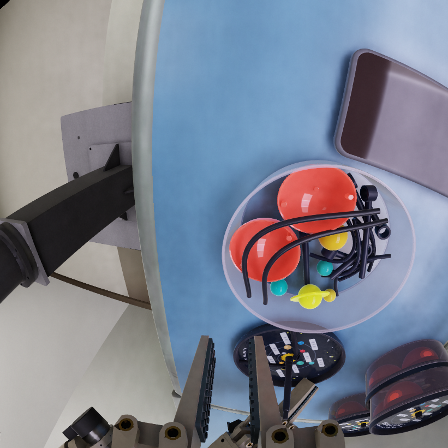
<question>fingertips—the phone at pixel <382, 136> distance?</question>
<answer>15.7 centimeters</answer>
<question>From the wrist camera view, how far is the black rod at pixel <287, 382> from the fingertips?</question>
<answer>13.5 centimeters</answer>
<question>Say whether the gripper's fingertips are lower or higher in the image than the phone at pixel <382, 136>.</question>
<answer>lower</answer>
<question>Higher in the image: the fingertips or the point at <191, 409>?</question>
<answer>the fingertips</answer>
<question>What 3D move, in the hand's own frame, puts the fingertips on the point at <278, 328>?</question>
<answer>4.0 centimeters right, 4.6 centimeters down, 7.7 centimeters forward</answer>
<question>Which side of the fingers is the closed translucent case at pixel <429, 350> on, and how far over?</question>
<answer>21.8 centimeters right</answer>
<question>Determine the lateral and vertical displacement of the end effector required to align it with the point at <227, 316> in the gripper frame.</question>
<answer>0.9 centimeters left, 4.7 centimeters down</answer>
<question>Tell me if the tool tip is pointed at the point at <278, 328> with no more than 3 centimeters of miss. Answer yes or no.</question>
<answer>no</answer>
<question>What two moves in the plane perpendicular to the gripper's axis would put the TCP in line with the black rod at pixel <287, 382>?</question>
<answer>5.4 centimeters right, 10.8 centimeters down</answer>
